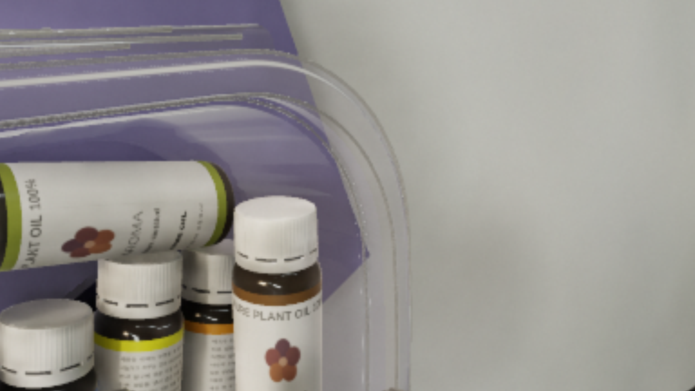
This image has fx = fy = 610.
Quick one: depth of the bottle near (x=263, y=377), in meters? No need to be exact.
Answer:
I'd say 0.16 m.
How far back from the lens is the spot at (x=89, y=341), in meters? No need to be exact.
Answer:
Around 0.14 m.
What distance separates the spot at (x=413, y=136) from the camera, in meters? No need to be exact.
Answer:
Estimated at 0.26 m.
Which is closer: the spot at (x=529, y=125), the spot at (x=665, y=214)?
Answer:
The spot at (x=529, y=125) is closest.
Tell which is farther away: the spot at (x=228, y=22) or the spot at (x=456, y=281).
Answer:
That would be the spot at (x=456, y=281).
